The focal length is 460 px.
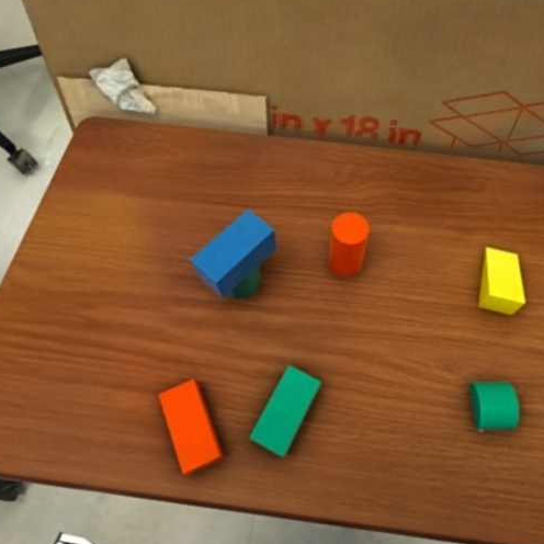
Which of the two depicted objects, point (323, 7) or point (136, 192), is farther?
point (136, 192)

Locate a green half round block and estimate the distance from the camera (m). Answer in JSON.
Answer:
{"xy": [502, 404], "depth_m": 0.330}

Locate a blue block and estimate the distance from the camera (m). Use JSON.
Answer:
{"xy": [248, 235], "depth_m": 0.347}

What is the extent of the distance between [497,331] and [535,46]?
9.76 inches

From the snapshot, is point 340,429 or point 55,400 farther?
point 55,400

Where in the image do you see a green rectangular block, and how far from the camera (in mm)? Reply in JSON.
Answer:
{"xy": [286, 415], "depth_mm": 342}

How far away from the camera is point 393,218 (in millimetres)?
427

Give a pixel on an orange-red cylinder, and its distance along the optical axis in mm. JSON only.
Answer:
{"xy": [349, 225], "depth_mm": 357}

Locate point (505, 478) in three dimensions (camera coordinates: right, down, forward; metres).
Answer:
(0.171, 0.151, 0.324)

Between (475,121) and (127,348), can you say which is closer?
(127,348)

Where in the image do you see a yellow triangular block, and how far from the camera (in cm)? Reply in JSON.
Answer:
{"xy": [508, 286], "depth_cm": 36.4}

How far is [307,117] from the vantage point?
0.481 m

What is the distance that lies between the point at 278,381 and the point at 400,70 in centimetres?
30.2

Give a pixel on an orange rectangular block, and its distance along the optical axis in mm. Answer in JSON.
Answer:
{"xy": [182, 409], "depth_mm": 350}

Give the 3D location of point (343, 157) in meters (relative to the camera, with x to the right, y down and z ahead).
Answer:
(0.074, -0.116, 0.462)

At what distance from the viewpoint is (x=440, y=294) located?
39.0cm

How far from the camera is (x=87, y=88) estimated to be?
0.502m

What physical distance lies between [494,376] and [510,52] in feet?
0.919

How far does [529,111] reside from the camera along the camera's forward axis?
0.421m

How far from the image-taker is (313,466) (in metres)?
0.340

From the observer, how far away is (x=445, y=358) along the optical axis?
1.200 ft

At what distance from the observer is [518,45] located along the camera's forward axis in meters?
0.380

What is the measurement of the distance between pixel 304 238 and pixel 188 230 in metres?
0.107
